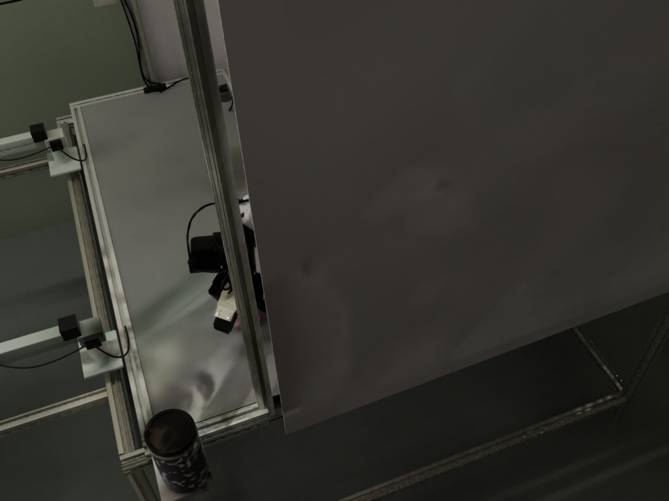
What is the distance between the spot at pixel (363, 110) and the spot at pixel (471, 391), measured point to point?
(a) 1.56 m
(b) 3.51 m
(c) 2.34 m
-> a
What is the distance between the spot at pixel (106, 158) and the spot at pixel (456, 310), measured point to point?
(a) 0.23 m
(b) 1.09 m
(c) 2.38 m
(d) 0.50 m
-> b
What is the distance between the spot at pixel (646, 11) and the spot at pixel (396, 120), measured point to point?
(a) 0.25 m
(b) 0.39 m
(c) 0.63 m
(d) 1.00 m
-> b
